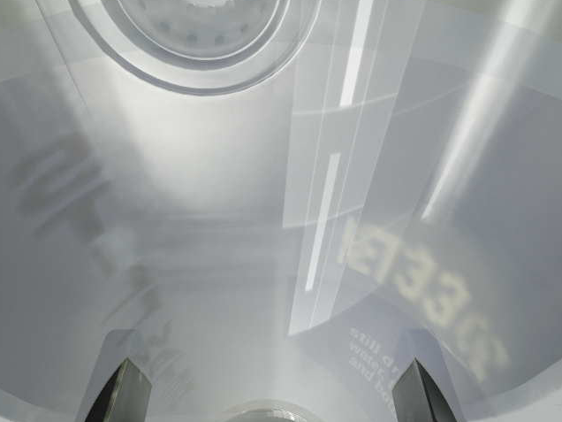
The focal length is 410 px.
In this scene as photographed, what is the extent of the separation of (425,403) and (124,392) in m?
0.062

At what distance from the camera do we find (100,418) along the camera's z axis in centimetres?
7.6

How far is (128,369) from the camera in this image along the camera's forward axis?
0.286 ft

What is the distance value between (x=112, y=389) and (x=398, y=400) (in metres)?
0.066

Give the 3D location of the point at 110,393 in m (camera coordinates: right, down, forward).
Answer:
(-0.034, 0.037, 0.080)

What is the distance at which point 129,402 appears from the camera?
0.087 m

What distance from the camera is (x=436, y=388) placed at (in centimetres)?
8.2

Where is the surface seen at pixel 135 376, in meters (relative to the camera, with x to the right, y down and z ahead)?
(-0.033, 0.038, 0.091)

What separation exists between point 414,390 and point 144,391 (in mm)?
63

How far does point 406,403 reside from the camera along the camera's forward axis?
9.3 centimetres

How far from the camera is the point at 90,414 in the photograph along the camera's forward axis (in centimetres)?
7.7

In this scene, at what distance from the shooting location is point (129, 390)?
87 millimetres

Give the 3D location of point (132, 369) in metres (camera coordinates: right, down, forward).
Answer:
(-0.033, 0.036, 0.090)

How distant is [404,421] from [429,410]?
18 mm

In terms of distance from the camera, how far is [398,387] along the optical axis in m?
0.099

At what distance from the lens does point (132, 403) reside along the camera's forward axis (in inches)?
3.48
